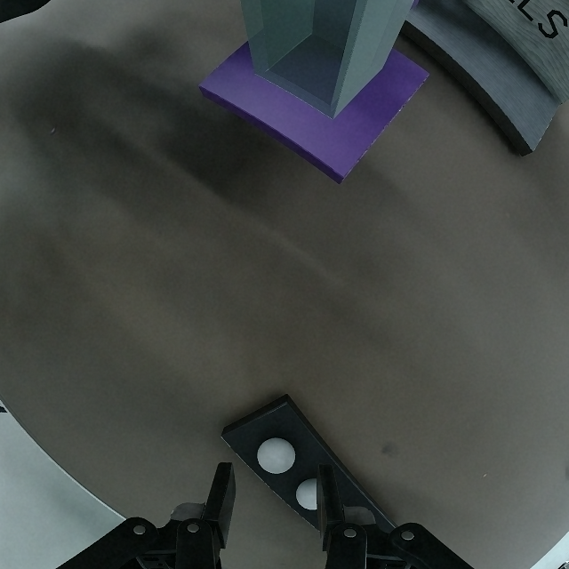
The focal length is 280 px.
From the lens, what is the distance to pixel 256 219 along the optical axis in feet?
0.449

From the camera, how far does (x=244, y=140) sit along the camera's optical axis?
0.439 feet

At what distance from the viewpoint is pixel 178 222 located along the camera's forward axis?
0.137m

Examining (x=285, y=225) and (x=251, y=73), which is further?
(x=285, y=225)

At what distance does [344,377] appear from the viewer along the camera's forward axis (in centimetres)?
14.2

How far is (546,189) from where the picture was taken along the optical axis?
0.133m

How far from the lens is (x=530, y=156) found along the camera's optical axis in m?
0.131

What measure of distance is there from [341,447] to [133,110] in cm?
24.1

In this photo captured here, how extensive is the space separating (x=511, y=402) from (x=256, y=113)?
9.10 inches

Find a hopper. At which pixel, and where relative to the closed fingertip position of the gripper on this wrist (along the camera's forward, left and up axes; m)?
[313,100], offset (-0.044, -0.012, 0.143)

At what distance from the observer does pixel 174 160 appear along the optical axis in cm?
13.5

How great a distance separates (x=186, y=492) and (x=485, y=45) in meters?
0.385

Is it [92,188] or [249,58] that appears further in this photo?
[92,188]

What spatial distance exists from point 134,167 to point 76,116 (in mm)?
77

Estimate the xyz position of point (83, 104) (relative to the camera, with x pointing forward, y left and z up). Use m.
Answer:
(0.131, 0.141, 0.126)

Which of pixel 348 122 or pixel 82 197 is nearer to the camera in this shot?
pixel 348 122

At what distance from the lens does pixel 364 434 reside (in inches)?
5.70

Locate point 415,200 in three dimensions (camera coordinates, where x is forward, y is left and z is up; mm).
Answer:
(135, -71, 45)
